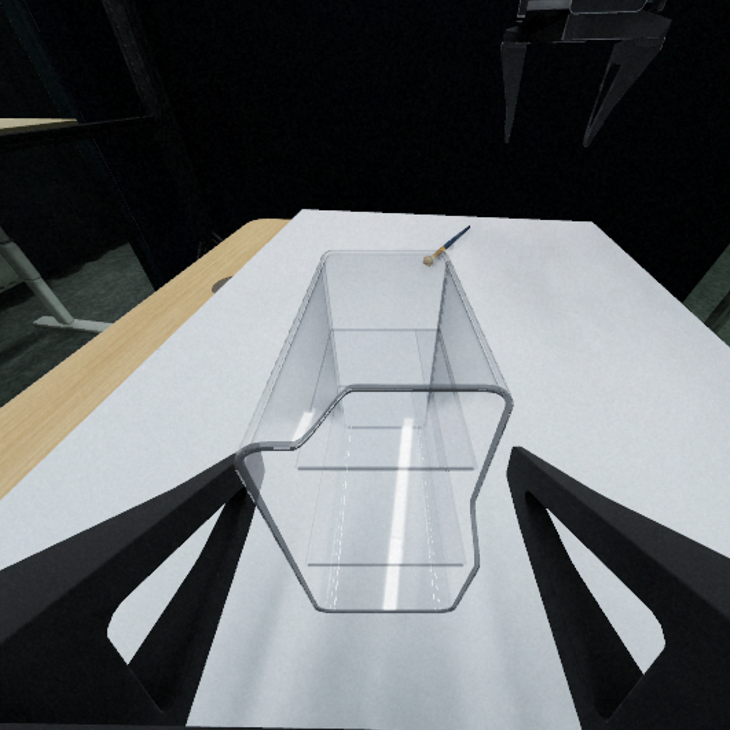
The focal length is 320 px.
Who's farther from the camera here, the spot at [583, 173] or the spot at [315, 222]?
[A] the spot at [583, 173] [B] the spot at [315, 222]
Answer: [A] the spot at [583, 173]
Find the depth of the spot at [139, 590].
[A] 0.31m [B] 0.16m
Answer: [B] 0.16m
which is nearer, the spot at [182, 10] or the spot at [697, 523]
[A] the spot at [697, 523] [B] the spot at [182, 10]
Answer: [A] the spot at [697, 523]
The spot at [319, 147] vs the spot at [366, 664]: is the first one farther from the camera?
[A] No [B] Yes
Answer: [B] Yes
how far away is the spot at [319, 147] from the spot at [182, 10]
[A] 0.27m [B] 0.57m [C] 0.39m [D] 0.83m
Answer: [B] 0.57m
